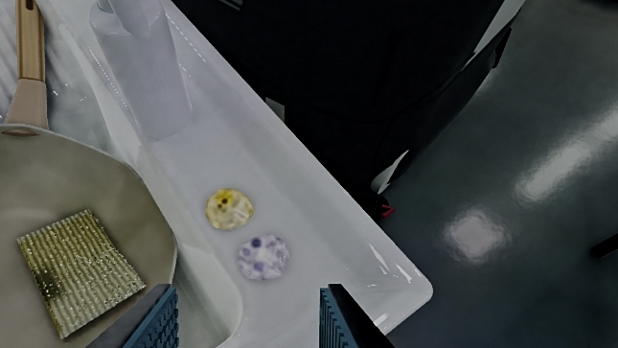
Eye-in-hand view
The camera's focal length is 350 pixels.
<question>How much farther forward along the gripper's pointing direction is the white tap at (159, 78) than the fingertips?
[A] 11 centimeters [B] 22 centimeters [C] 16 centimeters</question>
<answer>[C] 16 centimeters</answer>
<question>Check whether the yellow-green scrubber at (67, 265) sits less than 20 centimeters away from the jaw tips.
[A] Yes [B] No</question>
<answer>[B] No</answer>
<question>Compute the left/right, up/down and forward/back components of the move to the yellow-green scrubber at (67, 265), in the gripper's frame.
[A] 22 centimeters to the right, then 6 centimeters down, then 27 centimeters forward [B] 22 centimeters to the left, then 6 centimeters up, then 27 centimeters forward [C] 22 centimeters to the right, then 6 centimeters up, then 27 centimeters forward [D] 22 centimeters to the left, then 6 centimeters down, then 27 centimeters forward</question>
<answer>[D] 22 centimeters to the left, then 6 centimeters down, then 27 centimeters forward</answer>
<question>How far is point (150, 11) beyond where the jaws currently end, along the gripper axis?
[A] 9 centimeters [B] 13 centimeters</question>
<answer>[B] 13 centimeters</answer>
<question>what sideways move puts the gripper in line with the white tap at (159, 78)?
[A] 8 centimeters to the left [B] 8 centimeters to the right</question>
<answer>[A] 8 centimeters to the left</answer>
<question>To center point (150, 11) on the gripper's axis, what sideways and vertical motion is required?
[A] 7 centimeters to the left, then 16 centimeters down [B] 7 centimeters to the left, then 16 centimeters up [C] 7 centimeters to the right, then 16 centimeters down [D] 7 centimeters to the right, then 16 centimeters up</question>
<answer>[B] 7 centimeters to the left, then 16 centimeters up</answer>
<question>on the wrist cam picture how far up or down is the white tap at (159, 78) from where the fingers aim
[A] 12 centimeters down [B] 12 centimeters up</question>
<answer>[B] 12 centimeters up</answer>
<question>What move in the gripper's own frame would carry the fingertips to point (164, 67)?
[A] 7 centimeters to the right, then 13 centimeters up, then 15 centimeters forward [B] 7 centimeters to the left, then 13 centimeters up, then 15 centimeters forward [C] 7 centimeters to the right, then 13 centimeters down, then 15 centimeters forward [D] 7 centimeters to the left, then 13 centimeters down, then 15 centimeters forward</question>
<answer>[B] 7 centimeters to the left, then 13 centimeters up, then 15 centimeters forward</answer>
